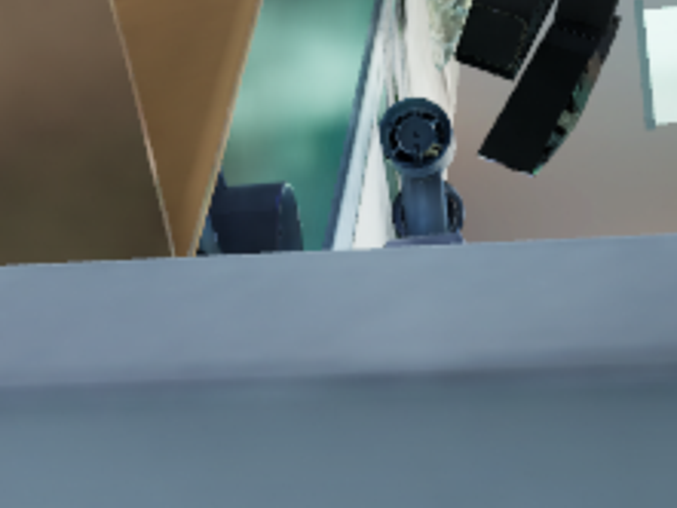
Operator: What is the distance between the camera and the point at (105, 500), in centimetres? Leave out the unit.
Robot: 31.3
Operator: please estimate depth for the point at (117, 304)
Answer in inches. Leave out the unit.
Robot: 12.9
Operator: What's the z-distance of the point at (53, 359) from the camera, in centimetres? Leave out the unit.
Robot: 31.4
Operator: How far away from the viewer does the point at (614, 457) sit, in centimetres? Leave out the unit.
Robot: 29.9
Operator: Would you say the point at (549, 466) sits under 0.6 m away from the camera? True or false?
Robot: True
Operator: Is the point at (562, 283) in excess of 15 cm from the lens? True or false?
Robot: True
